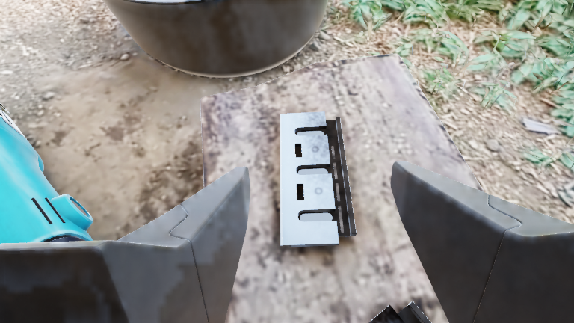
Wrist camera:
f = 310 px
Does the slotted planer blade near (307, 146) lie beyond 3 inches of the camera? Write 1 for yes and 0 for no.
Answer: 1
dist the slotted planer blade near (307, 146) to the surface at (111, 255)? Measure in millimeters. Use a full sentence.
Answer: As the crow flies, the slotted planer blade near (307, 146) to the surface at (111, 255) is 143 millimeters.
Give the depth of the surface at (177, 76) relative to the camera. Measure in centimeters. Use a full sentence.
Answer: In this image, the depth of the surface at (177, 76) is roughly 30.3 centimeters.
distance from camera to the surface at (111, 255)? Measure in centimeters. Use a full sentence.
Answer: Looking through the camera, the surface at (111, 255) is about 3.8 centimeters away.
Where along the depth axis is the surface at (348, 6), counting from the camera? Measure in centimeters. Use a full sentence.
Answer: From the lens, the surface at (348, 6) is about 34.4 centimeters away.
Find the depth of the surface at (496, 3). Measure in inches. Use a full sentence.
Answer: Along the camera's viewing axis, the surface at (496, 3) is 12.0 inches out.
